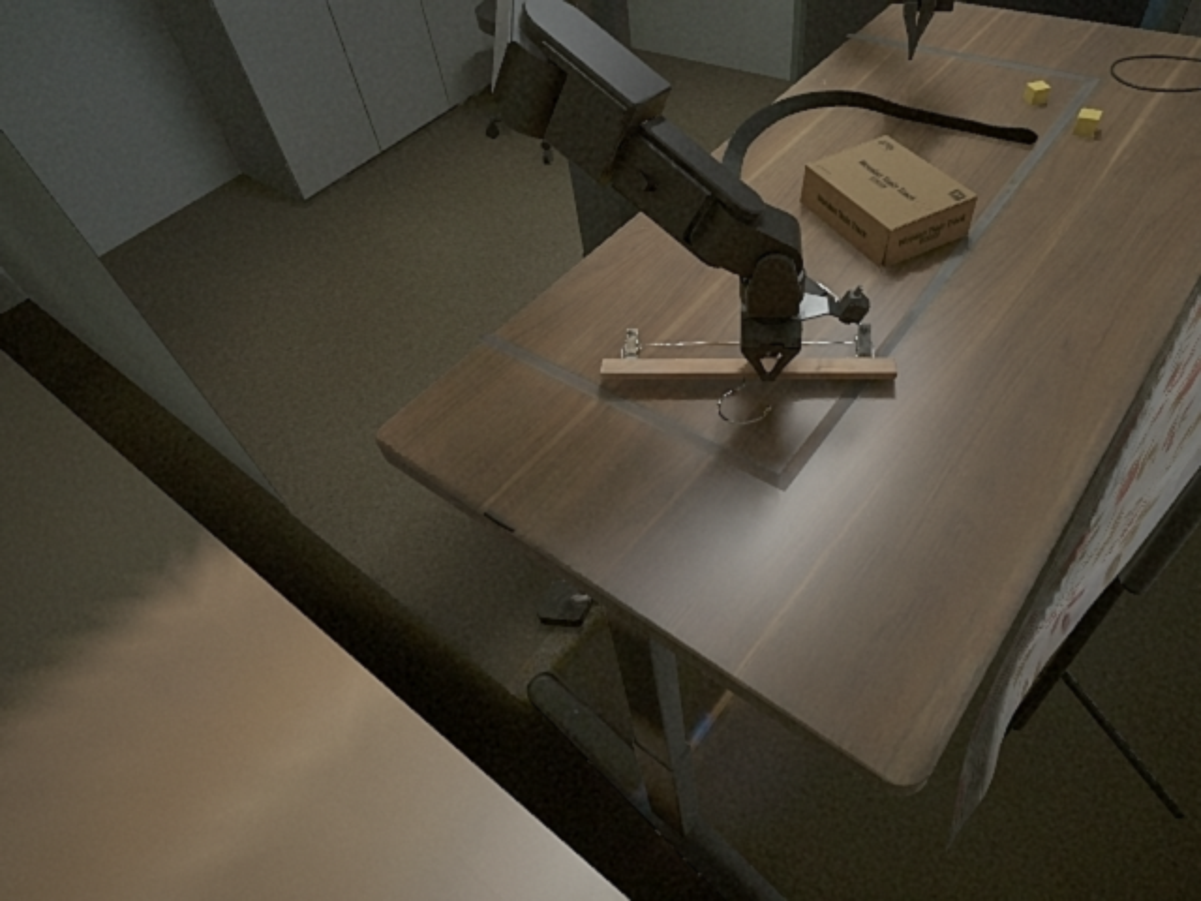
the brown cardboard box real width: 0.221 metres.
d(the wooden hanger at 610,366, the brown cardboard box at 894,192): 0.482 metres.
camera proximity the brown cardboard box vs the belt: The brown cardboard box.
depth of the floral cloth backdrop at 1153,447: 0.673 metres.
